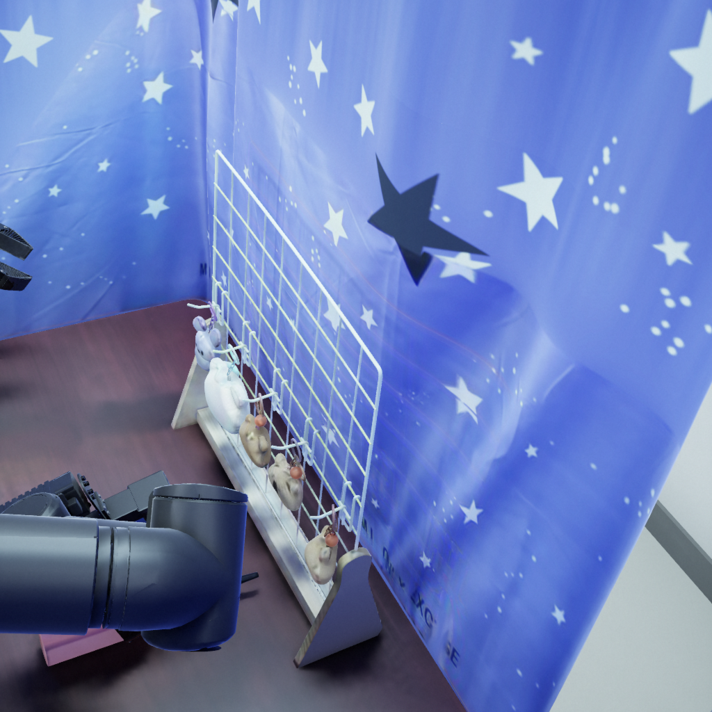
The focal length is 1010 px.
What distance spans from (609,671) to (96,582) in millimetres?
1715

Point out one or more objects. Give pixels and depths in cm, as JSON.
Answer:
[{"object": "lavender plush keychain", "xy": [204, 353], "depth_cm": 142.3}, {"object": "beige plush keychain", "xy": [290, 494], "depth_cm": 124.0}, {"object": "white plush keychain", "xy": [232, 414], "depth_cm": 134.2}, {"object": "white wire grid display rack", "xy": [355, 612], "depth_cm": 124.8}]

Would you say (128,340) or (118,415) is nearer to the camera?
(118,415)

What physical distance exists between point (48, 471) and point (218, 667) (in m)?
0.41

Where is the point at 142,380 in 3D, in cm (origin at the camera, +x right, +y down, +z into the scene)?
(-34.4, 4.0, 163.0)

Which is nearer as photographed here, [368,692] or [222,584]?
[222,584]

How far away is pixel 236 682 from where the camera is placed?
124.5cm

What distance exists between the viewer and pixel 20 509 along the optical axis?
99.2 cm

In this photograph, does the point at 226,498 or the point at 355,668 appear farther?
the point at 355,668

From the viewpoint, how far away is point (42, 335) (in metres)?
1.69

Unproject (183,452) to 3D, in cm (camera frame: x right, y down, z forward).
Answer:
(-26.0, 14.5, 152.3)

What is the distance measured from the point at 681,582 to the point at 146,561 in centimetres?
193.3

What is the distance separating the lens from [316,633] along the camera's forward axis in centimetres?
123.3

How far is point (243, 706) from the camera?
1221 mm

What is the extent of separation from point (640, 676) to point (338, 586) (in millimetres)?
1252

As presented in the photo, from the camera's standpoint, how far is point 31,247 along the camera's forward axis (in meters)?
1.48

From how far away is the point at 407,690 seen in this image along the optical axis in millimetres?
1263

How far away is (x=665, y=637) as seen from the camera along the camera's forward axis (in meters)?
2.27
